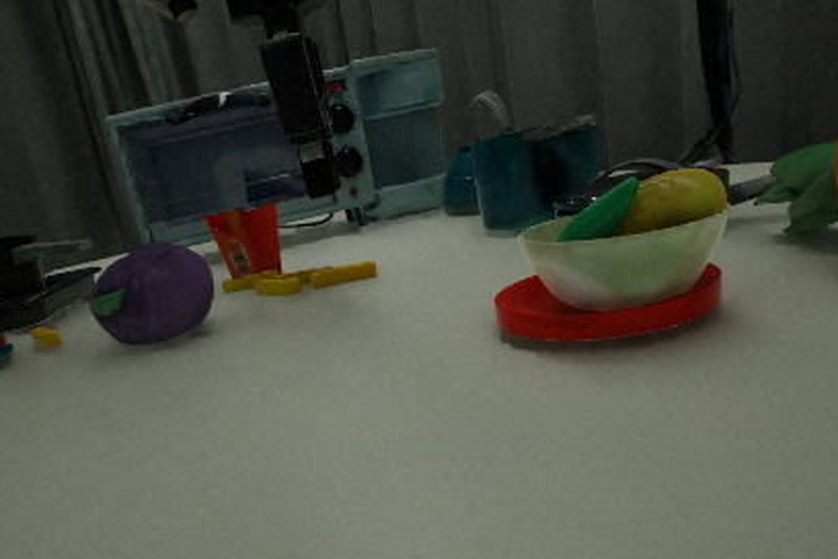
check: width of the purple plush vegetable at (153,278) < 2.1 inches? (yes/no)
No.
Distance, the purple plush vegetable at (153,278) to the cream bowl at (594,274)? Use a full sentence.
The distance from the purple plush vegetable at (153,278) to the cream bowl at (594,274) is 11.0 inches.
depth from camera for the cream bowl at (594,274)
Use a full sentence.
From where the picture was taken, the cream bowl at (594,274) is about 9.7 inches away.
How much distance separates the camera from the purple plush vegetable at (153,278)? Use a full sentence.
The distance between the lens and the purple plush vegetable at (153,278) is 16.3 inches.
